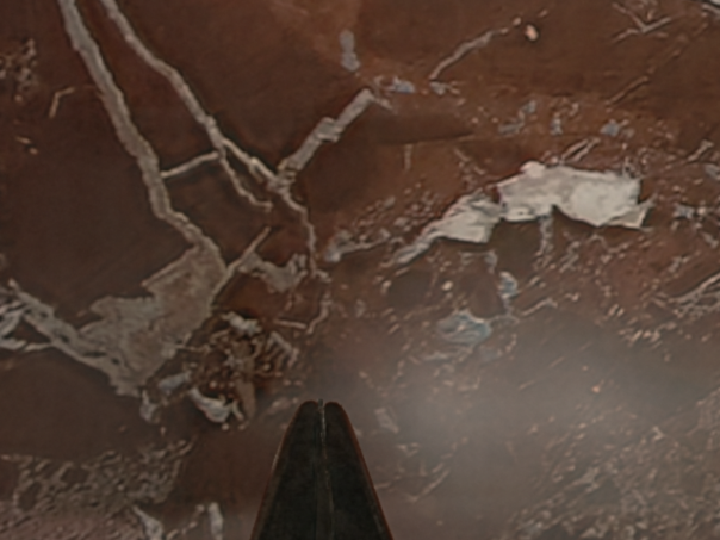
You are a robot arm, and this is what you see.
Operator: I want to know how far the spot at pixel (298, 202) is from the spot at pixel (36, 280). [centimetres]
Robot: ~6 cm
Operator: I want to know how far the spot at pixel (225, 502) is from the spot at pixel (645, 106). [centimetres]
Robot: ~12 cm
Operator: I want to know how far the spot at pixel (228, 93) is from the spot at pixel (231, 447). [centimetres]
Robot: ~8 cm
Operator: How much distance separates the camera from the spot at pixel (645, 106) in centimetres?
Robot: Around 11 cm.
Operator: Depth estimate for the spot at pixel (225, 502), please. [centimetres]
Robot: It's roughly 12 cm from the lens.
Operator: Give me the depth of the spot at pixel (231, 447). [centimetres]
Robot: It's roughly 12 cm from the lens.
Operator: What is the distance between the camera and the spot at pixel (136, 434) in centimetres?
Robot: Its depth is about 12 cm.
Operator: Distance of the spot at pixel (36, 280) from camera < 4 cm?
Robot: No
